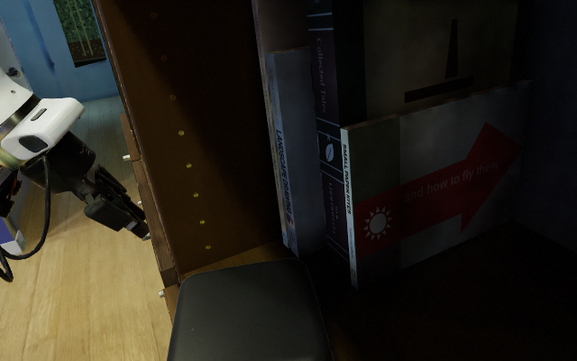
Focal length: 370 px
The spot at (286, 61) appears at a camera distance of 0.314 metres.
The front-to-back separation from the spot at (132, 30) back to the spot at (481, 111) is 0.060 metres.
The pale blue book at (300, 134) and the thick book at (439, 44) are 0.139 metres apart.
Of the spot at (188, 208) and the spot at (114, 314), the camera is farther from the spot at (114, 314).
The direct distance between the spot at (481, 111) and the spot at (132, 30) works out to 0.307 metres.
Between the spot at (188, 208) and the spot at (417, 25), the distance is 0.259 metres.
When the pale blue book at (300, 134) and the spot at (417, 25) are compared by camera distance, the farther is the pale blue book at (300, 134).
